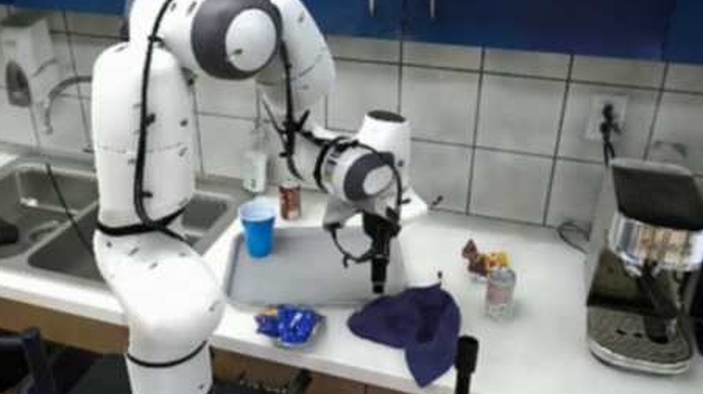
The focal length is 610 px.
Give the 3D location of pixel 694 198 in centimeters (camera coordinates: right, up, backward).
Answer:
(64.2, -0.1, -115.3)

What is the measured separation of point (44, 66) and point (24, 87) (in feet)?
0.28

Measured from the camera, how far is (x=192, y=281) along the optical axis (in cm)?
71.9

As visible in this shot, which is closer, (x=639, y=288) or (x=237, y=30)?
(x=237, y=30)

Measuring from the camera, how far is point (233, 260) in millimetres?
1462

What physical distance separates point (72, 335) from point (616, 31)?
4.354ft

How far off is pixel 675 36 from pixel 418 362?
72.6 centimetres

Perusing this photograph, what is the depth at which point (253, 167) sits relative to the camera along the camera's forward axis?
1.73 metres

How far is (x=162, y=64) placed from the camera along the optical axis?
2.160 ft

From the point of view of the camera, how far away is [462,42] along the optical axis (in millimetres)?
1098

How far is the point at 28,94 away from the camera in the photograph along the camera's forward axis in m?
1.81

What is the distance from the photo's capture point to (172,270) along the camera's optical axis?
72.6 cm

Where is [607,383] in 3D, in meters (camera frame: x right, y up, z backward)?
(0.472, -0.343, -1.161)

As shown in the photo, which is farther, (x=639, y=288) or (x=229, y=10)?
(x=639, y=288)

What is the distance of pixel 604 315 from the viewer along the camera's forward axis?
1.26m

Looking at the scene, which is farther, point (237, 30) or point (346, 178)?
point (346, 178)

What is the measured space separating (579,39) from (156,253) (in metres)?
0.77
